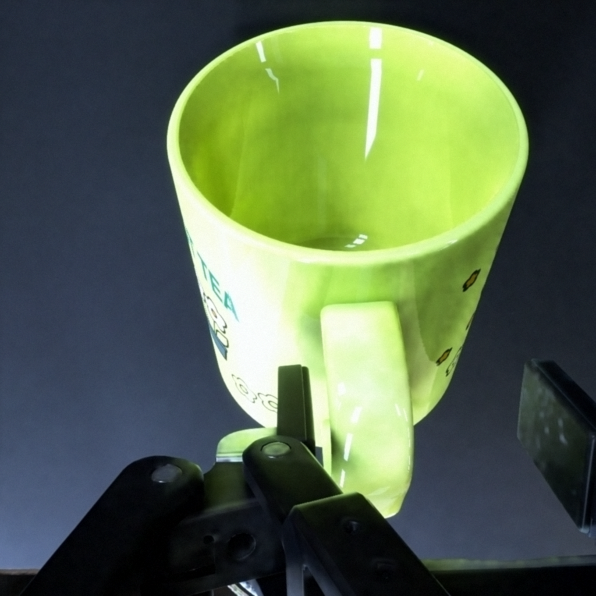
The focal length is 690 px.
three-part fingertip move to the yellow green mug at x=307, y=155 ... left 0.9 inches, up 2.0 inches and forward 2.8 inches
three-part fingertip move to the spot at x=89, y=4 ... left 3.2 inches, up 3.6 inches and forward 1.9 inches
fingertip-to-spot at x=174, y=366 lateral offset ... left 3.3 inches
the spot at x=472, y=378 forward offset from the gripper tips along the approach axis ... 6.6 inches
the spot at x=174, y=366 z distance from camera ... 13.1 inches
hand lateral shift for the spot at x=472, y=378 ... right 2.5 inches
